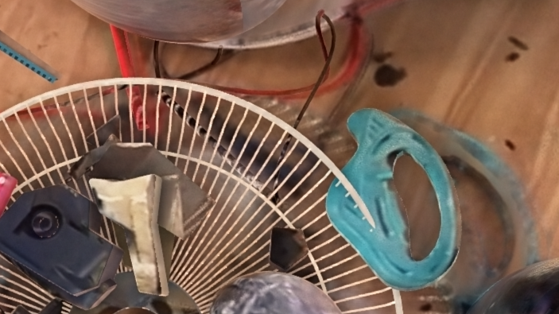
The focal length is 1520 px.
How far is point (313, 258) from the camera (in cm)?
99.3
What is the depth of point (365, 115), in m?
0.995
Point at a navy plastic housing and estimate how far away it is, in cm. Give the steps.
Position in the image: (56, 244)
Edges: (14, 202), (116, 283)
Apparent span = √((116 - 14)² + (283 - 202)²) = 130 px
True span ≈ 8.1 cm
Distance = focal length · true span / apparent span = 1520 · 8.1 / 130 = 94.7 cm
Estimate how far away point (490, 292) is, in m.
0.959
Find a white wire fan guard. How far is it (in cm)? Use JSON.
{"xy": [184, 306], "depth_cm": 97.1}
